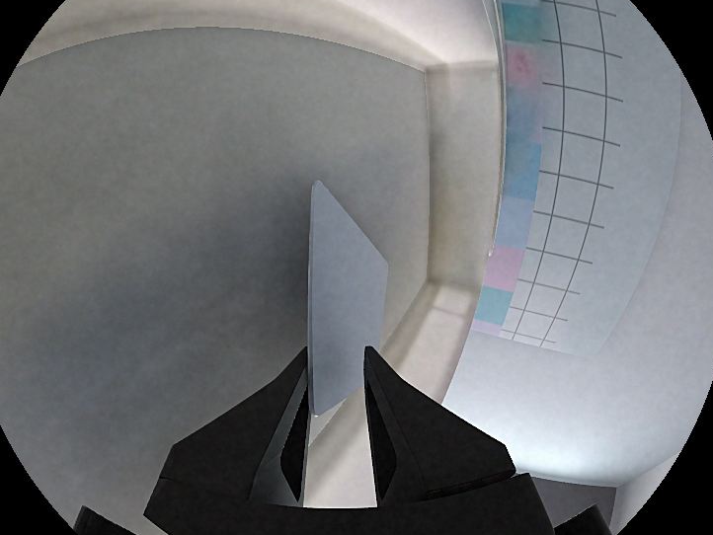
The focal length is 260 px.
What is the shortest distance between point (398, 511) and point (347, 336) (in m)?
0.091

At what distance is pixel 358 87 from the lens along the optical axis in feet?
0.419

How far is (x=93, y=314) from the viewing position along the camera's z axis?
0.047 meters

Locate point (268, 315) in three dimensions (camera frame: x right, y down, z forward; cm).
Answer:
(-3.9, 2.1, 11.1)

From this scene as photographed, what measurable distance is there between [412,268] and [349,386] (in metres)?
0.175

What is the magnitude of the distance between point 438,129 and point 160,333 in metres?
0.280

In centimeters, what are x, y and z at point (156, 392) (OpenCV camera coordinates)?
(-7.0, 4.5, 6.7)

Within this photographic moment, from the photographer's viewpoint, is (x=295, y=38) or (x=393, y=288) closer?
(x=295, y=38)

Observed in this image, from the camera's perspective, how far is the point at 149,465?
0.062 meters

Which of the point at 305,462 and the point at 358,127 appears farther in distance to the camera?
the point at 358,127

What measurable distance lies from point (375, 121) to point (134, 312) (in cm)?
16.2

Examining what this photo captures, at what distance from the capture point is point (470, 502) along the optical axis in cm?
2.9

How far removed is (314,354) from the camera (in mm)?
88

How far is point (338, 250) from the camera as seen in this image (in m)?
0.108

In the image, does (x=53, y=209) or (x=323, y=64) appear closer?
(x=53, y=209)

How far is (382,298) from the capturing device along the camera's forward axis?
0.626ft

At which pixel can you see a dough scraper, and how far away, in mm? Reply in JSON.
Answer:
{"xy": [355, 295], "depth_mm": 129}

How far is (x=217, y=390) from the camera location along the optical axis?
0.302ft
